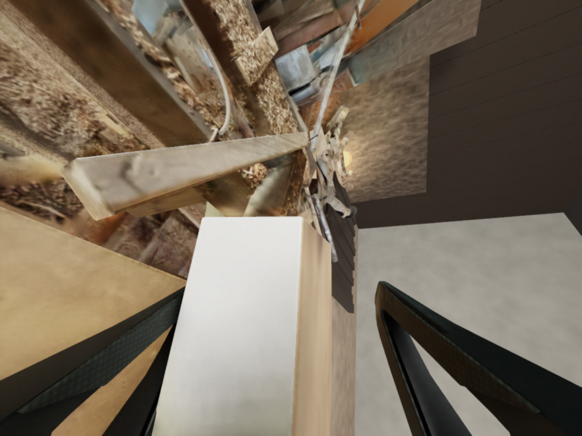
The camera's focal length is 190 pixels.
**Question:** Tell me the distance between the camera and point (221, 405). Measure in cm.
**Answer:** 6.1 centimeters

**Question:** How far does the wooden board at (113, 176) sit from point (289, 226) in cm?
**Answer:** 9.1 centimeters

**Question:** Estimate the distance from the camera to point (301, 135). Measure in cm.
**Answer:** 35.0 centimeters

